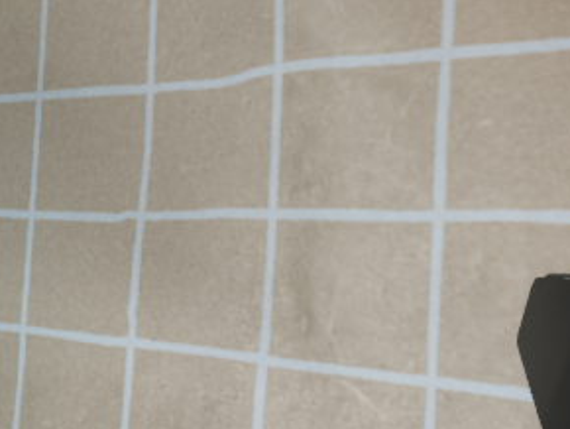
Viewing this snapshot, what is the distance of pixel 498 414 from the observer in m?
0.177

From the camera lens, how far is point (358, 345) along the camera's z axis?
0.196m

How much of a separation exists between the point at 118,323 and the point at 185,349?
0.088 ft

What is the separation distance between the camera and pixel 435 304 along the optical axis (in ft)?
0.612

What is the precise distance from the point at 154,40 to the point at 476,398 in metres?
0.141

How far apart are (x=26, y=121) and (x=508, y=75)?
0.534 feet

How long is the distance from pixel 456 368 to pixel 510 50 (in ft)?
0.245

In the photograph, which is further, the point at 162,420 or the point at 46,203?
the point at 46,203

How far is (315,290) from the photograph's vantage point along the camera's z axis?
204 millimetres

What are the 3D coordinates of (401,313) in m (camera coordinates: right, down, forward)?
(0.028, 0.024, 0.191)

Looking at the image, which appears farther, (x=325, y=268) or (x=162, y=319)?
(x=162, y=319)

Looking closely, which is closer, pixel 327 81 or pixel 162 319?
pixel 327 81

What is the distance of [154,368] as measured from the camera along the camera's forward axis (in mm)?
230

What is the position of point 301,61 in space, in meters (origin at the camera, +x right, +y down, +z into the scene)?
(0.004, -0.040, 0.212)

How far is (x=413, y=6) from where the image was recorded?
0.198 m

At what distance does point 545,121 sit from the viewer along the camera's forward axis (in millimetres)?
178

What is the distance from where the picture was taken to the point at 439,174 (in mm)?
188

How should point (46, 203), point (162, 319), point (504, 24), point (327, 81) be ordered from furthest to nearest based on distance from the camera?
1. point (46, 203)
2. point (162, 319)
3. point (327, 81)
4. point (504, 24)

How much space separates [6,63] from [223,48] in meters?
0.093

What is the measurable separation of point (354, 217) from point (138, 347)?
81 millimetres

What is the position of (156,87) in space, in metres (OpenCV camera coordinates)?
(-0.039, -0.038, 0.240)

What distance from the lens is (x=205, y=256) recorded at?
0.735 ft

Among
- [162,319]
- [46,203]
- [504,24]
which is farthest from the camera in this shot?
[46,203]
